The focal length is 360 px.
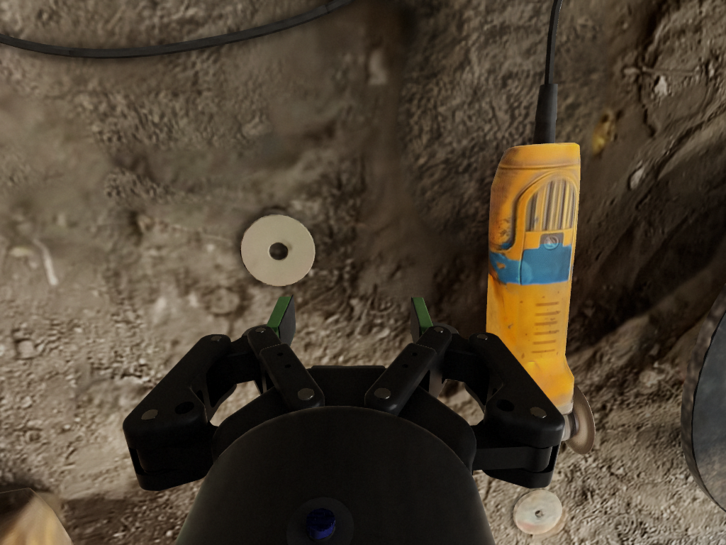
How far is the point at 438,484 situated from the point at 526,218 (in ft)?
0.758

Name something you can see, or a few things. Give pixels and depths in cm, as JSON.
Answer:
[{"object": "washer", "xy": [257, 252], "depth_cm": 30.5}, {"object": "yellow angle grinder", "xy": [537, 228], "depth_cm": 26.4}, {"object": "round beige disc", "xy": [538, 524], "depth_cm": 41.4}]

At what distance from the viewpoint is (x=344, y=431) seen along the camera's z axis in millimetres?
78

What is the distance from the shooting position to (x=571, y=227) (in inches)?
10.52

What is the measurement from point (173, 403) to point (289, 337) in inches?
3.17

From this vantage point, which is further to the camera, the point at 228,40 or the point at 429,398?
the point at 228,40

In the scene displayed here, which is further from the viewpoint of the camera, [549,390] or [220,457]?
[549,390]

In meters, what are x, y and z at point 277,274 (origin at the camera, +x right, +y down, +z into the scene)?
(-0.073, 0.002, 0.312)

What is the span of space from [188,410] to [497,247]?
9.42 inches

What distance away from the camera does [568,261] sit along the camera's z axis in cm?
27.3

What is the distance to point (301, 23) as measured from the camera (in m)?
0.263

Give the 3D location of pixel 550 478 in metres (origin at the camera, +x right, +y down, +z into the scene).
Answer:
(0.062, 0.068, 0.120)

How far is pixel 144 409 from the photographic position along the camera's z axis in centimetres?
12.0

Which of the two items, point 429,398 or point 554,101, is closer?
point 429,398

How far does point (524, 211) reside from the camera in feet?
0.863

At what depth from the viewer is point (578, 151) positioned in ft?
0.858

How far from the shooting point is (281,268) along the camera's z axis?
0.311m

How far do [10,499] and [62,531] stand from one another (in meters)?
0.053
